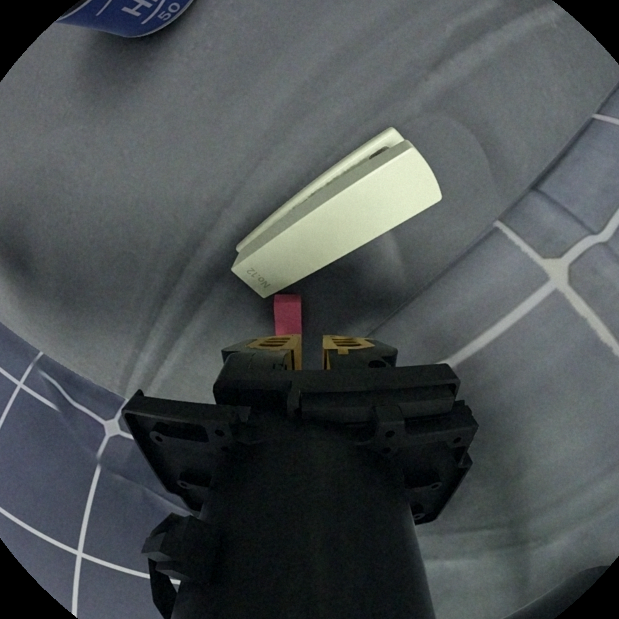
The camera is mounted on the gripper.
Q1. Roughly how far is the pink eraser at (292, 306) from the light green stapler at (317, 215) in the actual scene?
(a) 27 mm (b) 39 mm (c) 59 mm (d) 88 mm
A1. (d)

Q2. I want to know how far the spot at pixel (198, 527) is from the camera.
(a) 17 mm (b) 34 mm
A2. (b)

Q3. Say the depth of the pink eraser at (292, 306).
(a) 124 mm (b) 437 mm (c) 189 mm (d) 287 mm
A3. (c)

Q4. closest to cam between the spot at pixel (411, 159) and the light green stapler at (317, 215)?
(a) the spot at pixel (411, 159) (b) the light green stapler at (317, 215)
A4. (a)

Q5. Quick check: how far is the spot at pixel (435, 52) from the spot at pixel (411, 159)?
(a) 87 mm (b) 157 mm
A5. (a)

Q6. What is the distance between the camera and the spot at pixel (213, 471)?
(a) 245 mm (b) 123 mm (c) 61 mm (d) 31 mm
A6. (c)

